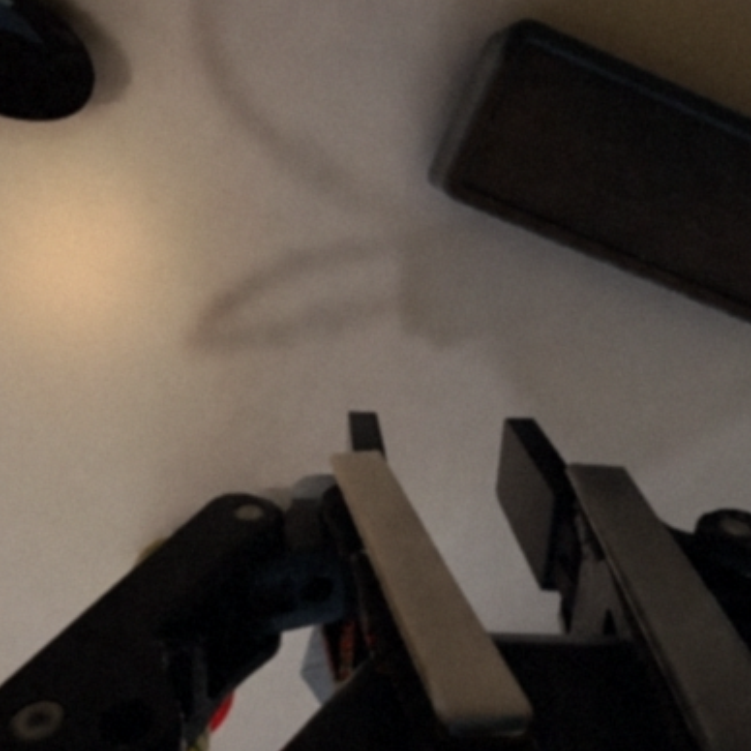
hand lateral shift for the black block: 2.6 in to the right.
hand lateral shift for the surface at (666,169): 2.7 in to the right.
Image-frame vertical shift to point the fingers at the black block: Up.
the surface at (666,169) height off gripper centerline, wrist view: 2.5 in up.
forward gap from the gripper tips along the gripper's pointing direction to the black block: 2.0 in.
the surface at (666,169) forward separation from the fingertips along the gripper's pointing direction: 2.0 in.
